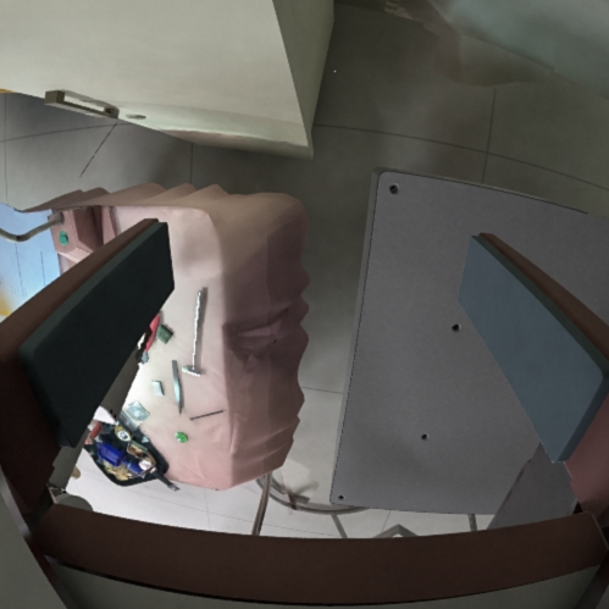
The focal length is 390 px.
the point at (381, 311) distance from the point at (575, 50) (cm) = 63
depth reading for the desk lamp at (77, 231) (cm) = 51
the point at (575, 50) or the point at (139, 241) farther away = point at (575, 50)
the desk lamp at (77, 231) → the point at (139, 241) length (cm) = 53
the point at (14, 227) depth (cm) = 57
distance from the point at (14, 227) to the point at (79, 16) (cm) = 63
